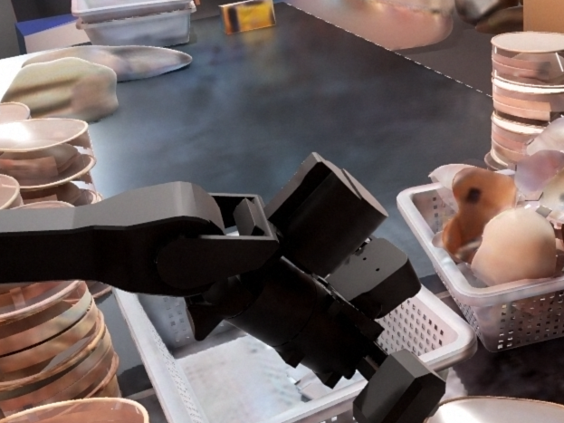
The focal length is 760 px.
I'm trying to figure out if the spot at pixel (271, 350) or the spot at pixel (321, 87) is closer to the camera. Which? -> the spot at pixel (271, 350)
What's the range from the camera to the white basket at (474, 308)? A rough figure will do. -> 0.9m
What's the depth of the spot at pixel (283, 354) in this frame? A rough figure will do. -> 0.5m
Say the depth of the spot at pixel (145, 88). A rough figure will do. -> 2.3m
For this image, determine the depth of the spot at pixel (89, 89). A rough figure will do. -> 2.0m
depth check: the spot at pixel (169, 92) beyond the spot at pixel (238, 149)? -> yep
